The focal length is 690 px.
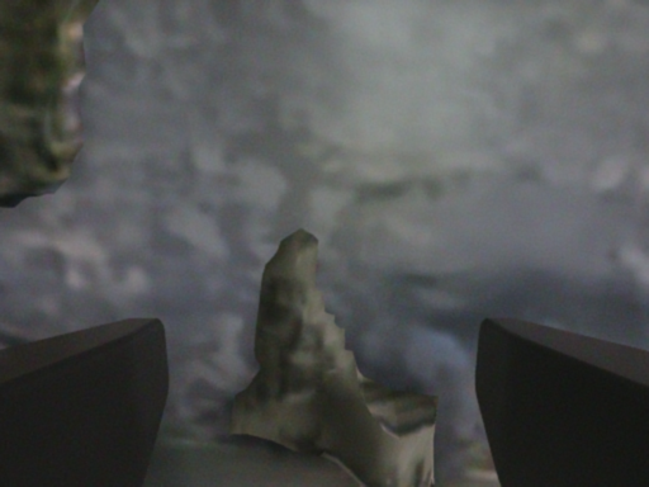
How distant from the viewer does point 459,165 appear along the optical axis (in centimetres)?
12.2

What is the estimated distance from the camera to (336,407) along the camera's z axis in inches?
5.23

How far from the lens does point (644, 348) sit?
0.136 m

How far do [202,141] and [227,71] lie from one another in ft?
0.042

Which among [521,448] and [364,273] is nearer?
[521,448]

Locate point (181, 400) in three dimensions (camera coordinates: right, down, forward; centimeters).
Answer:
(-2.9, 3.2, 14.0)

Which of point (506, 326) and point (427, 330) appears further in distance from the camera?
point (427, 330)

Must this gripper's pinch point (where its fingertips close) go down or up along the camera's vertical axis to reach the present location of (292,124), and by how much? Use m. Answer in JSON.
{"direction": "up", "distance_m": 0.033}

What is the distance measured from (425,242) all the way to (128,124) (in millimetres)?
57

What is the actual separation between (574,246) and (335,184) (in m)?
0.046

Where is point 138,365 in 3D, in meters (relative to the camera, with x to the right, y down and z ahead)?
(-0.020, 0.013, 0.075)

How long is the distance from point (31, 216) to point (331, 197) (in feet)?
0.179

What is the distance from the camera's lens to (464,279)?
130 mm

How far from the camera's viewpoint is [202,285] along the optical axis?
13.1 centimetres

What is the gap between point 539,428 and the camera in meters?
0.066

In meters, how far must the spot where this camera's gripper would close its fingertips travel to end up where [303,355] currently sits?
0.045

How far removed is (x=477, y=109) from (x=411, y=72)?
1.3 centimetres

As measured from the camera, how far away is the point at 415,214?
12.6 cm

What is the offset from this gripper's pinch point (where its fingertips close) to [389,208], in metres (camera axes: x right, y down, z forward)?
(0.012, -0.019, 0.037)

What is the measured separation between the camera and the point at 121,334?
0.072 metres

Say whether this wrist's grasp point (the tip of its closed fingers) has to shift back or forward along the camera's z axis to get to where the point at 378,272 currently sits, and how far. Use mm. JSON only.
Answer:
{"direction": "forward", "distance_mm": 42}

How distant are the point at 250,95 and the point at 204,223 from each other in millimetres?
25

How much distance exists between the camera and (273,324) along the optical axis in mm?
132

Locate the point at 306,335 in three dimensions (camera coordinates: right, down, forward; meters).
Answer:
(-0.003, 0.017, 0.131)

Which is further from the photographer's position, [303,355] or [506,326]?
[303,355]
